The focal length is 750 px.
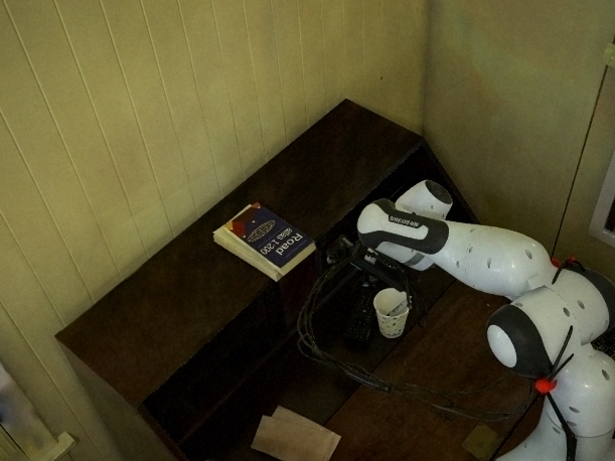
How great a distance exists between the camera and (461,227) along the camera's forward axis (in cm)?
127.0

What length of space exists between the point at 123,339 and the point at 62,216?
0.972 ft

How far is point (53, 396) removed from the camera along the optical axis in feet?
5.812

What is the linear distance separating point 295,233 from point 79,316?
0.517 metres

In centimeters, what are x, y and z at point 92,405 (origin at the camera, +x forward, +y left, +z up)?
(190.8, 55.1, -44.7)

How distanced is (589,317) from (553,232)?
144.4cm

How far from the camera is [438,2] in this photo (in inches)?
87.85

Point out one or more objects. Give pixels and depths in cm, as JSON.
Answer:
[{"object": "black remote control", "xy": [354, 330], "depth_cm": 186.0}, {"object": "thick dark blue book", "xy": [261, 227], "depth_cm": 172.6}, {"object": "brown folded paper", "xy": [317, 441], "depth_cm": 169.2}]

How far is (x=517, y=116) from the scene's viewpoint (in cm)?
228.8

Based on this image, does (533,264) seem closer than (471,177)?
Yes

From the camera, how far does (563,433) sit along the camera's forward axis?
1144 millimetres

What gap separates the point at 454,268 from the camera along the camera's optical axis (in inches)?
49.62

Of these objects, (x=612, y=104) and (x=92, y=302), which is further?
(x=612, y=104)

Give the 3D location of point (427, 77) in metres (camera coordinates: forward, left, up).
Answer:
(2.457, -0.393, 0.504)

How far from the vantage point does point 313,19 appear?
1.849 metres

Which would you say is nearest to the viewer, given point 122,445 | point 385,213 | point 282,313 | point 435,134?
point 385,213

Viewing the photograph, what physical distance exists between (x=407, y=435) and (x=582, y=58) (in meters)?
1.096

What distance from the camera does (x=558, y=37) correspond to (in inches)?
79.43
